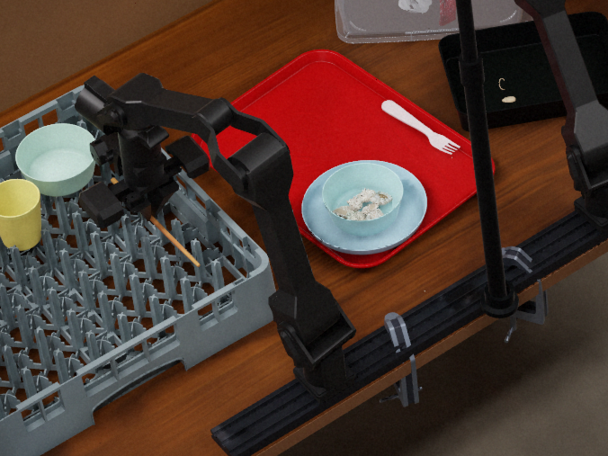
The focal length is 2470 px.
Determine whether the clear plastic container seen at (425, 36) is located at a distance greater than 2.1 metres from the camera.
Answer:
yes
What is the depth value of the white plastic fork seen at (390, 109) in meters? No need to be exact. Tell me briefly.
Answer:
Estimated at 3.8 metres.
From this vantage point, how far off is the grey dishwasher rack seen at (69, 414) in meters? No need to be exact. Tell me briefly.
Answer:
Approximately 3.4 metres.
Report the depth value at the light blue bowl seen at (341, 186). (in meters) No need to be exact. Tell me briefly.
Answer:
Maybe 3.6 metres.
